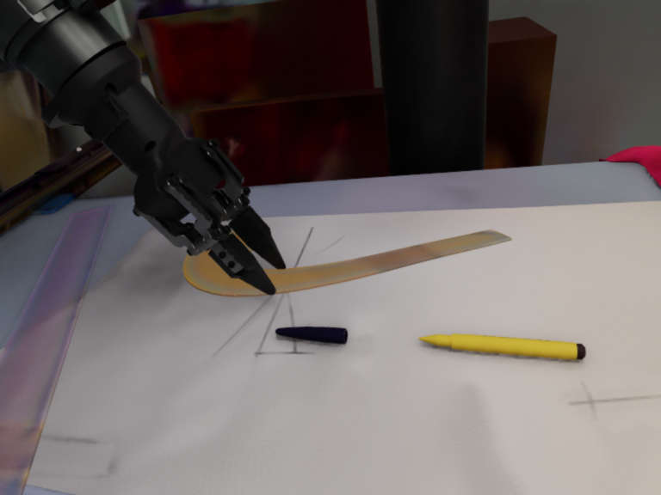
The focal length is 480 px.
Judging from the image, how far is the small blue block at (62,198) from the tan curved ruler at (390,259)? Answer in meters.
about 0.50 metres
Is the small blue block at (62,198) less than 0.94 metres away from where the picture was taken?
yes
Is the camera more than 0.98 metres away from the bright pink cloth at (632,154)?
no
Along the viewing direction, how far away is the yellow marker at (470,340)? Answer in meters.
about 0.30 metres
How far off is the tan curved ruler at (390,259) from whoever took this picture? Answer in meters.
about 0.40 metres
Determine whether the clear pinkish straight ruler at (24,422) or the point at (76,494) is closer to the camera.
the point at (76,494)
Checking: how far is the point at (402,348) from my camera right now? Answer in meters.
about 0.32 metres
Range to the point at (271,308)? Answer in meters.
about 0.38 metres
